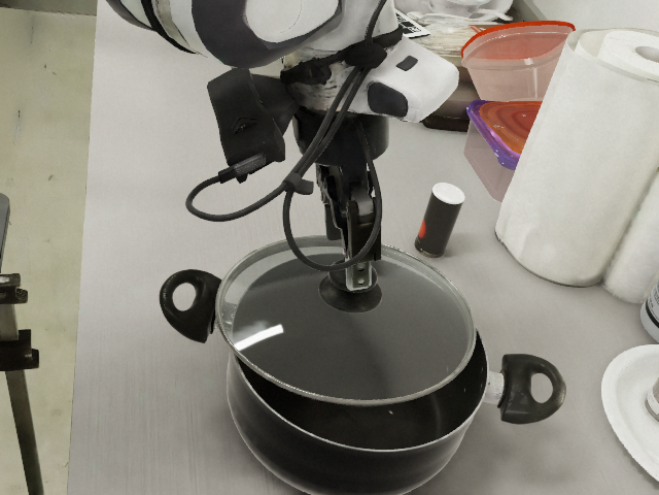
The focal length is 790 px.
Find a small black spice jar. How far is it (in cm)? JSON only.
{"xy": [429, 232], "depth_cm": 97.9}
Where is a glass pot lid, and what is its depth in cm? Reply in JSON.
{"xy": [297, 339], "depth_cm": 67.7}
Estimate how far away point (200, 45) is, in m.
0.489
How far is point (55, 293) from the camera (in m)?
2.070
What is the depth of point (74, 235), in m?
2.249
